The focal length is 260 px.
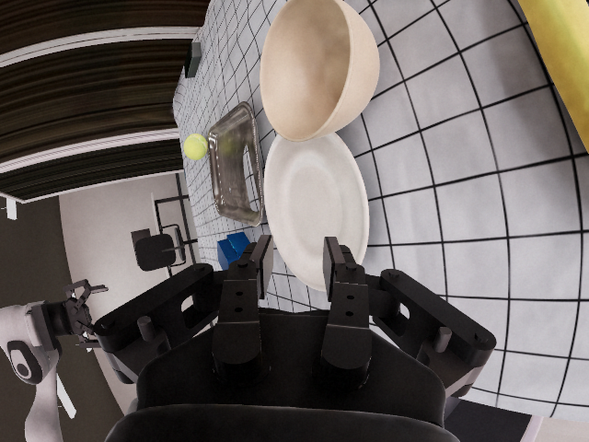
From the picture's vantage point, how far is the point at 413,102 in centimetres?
15.8

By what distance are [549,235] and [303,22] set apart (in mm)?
236

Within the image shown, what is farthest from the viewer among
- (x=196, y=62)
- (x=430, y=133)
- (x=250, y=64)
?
(x=196, y=62)

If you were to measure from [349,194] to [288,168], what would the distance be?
4.12 inches

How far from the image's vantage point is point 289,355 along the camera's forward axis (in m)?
0.065

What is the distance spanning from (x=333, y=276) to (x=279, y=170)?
0.701 ft

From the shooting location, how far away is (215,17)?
44.1cm

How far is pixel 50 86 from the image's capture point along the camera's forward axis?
48.7 cm

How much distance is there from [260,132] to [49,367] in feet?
2.235

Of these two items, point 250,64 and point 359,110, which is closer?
point 359,110

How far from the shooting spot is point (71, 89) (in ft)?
1.813

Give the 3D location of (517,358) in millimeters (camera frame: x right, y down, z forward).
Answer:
(146, 90, 112)

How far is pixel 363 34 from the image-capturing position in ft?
0.415

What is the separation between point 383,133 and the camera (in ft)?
0.617

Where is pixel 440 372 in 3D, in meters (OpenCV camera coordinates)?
(0.044, 0.045, 0.062)

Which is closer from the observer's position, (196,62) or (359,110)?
(359,110)

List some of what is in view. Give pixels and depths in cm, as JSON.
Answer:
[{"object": "yellow green tennis ball", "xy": [192, 146], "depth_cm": 57.6}, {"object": "black board eraser", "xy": [191, 60], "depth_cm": 55.2}, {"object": "silver tray", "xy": [228, 147], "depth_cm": 47.4}, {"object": "beige bowl", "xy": [312, 87], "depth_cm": 22.4}]

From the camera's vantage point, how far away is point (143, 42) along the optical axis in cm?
55.0
